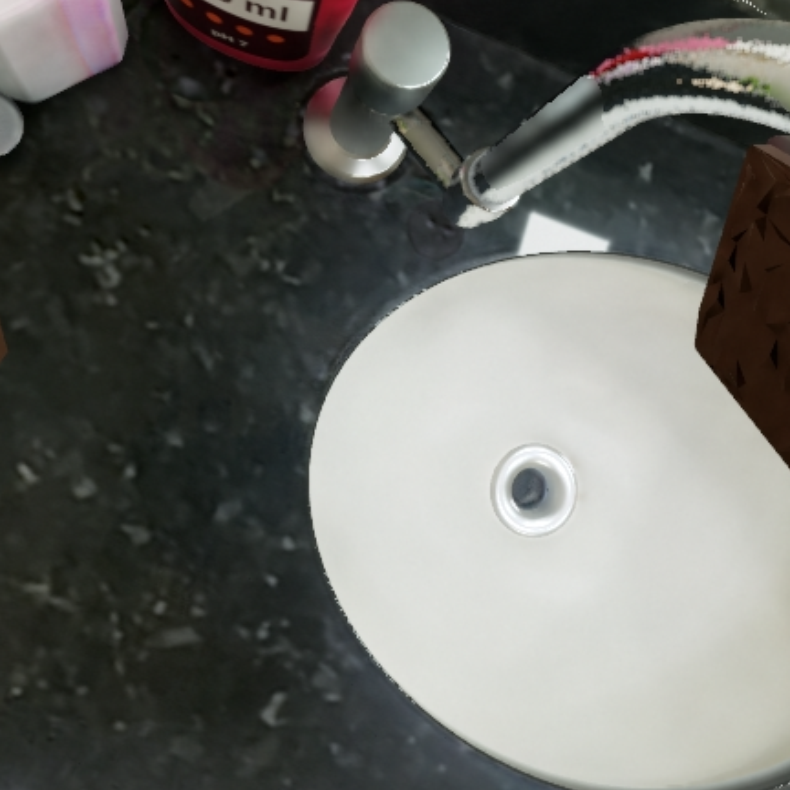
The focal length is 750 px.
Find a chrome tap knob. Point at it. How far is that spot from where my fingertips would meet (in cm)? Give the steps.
Where the fingertips would meet: pixel (353, 254), depth ≈ 8.7 cm
Chrome tap knob: pixel (410, 64), depth ≈ 25.0 cm
Ahead = object depth - fingertip depth = 25.0 - 8.7 = 16.3 cm
Right of the fingertips ≈ 1.7 cm
Down from the fingertips ≈ -8.9 cm
Straight-line distance = sqrt(ahead^2 + right^2 + down^2) = sqrt(16.3^2 + 1.7^2 + (-8.9)^2) = 18.6 cm
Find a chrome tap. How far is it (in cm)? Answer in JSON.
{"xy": [337, 141], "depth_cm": 32.2}
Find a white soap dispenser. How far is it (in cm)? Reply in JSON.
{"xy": [72, 33], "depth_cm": 27.3}
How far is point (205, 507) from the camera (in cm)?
31.3
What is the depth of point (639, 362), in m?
0.467
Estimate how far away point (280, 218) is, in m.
0.325
